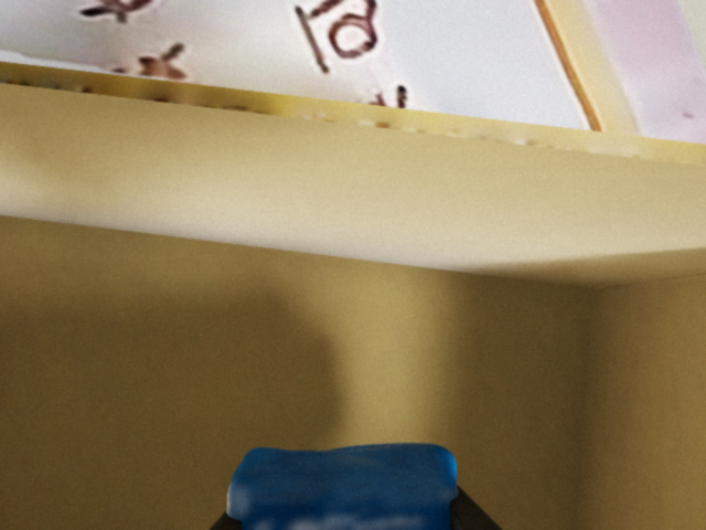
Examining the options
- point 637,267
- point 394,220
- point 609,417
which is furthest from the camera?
point 609,417

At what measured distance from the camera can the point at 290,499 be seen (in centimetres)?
9.5

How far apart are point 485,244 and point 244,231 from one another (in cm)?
5.9

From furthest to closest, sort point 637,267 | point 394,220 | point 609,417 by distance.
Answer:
1. point 609,417
2. point 637,267
3. point 394,220

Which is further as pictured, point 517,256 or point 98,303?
point 98,303

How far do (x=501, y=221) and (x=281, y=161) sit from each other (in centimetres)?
4.0

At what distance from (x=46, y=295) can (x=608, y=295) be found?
0.535 ft

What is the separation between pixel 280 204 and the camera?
0.323ft

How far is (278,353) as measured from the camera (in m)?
0.163

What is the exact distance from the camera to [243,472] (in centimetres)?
10.1

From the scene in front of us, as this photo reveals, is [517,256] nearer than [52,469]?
Yes

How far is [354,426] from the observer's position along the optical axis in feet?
0.530

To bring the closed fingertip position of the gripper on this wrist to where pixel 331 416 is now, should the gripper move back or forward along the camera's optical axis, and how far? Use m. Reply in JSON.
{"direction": "forward", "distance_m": 0.054}

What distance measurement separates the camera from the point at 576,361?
0.542 ft

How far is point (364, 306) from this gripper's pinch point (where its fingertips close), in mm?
68

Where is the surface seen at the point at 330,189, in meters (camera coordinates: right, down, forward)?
(-0.003, -0.011, 0.083)

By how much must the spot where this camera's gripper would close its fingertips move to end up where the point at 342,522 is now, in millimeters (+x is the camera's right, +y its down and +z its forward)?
(0, -5, -13)

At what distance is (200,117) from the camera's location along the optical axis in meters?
0.058

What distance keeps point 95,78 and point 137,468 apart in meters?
0.135

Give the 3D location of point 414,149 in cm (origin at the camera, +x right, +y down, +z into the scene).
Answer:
(0.7, -1.2, 6.0)

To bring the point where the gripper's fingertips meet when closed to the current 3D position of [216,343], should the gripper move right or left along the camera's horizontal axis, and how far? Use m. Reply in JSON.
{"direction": "left", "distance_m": 0.039}

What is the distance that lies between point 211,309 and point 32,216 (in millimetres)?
58

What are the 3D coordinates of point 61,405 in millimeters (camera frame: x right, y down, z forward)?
(-85, 41, 159)

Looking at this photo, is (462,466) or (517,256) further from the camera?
(462,466)

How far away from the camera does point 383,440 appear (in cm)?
16.1

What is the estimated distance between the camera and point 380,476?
0.097 metres
